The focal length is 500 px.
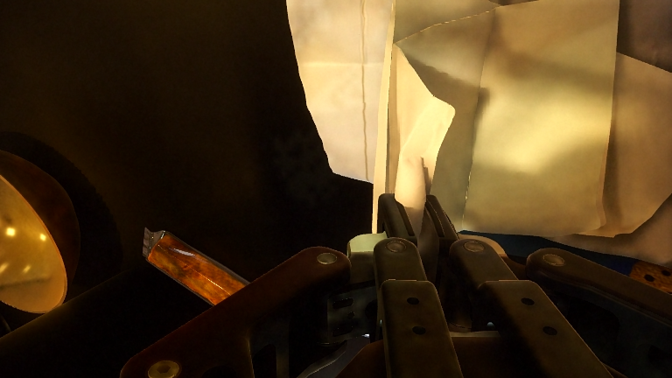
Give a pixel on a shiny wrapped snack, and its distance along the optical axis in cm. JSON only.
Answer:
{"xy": [194, 266], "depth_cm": 39.6}

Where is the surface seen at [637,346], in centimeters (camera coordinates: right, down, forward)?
(6.5, 3.4, 10.7)

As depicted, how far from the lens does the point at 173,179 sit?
0.383 m

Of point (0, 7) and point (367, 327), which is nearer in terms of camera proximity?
point (367, 327)

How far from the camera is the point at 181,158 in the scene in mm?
369

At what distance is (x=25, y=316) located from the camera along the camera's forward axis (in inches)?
23.10

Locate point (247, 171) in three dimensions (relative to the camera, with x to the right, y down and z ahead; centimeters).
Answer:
(-6.3, -1.2, 35.2)

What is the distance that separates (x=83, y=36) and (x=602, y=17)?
1.056ft

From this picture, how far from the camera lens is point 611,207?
9.49 inches

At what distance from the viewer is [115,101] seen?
36.5cm

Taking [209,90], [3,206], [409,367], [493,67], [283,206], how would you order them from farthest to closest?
[3,206] > [283,206] > [209,90] > [493,67] > [409,367]

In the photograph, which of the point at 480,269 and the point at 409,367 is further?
the point at 480,269

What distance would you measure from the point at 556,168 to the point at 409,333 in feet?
0.527

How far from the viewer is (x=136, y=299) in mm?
397

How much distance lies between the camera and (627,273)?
0.834 ft

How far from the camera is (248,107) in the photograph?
1.064ft

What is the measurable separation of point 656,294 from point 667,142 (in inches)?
5.30

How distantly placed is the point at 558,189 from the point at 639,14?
0.077 metres
